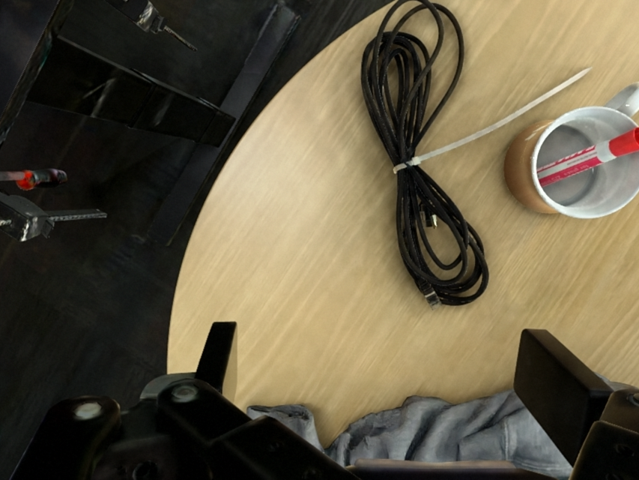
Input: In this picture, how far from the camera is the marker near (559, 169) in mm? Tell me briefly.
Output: About 480 mm from the camera.
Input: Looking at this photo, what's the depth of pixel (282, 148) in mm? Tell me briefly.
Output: Maybe 552 mm.
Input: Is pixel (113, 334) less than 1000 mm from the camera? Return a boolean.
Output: False
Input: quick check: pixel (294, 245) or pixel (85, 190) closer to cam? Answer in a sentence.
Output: The nearer one is pixel (294, 245).
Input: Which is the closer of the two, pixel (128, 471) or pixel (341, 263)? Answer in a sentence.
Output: I'd say pixel (128, 471).
